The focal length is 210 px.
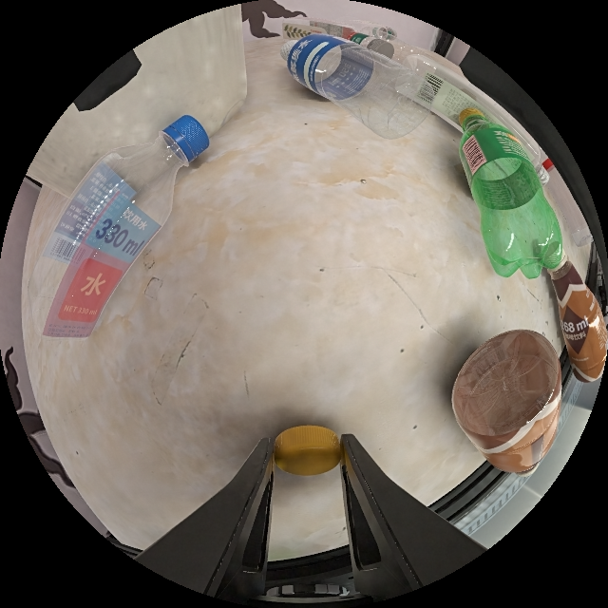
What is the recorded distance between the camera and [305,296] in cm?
10.4

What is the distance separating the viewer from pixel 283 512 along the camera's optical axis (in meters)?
0.09

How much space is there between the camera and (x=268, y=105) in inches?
4.91

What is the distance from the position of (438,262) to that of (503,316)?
0.07 m

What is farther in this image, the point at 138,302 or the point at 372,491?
the point at 138,302

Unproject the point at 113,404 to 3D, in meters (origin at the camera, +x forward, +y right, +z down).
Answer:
(0.093, -0.133, 0.070)

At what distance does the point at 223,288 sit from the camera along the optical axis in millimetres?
104

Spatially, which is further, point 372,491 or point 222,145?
point 222,145

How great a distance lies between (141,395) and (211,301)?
7.9 centimetres

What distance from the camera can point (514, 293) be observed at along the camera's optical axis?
0.11 m

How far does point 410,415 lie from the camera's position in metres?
0.10

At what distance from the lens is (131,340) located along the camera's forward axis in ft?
0.33

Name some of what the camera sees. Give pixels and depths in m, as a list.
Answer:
- green plastic bottle (504, 191): 0.070 m

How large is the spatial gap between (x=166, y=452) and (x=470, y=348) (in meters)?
0.20

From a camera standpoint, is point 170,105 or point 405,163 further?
point 405,163

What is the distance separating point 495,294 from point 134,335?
0.789 feet

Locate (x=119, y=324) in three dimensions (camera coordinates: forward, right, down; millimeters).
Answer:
(100, -120, 13)

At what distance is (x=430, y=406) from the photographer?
97 mm
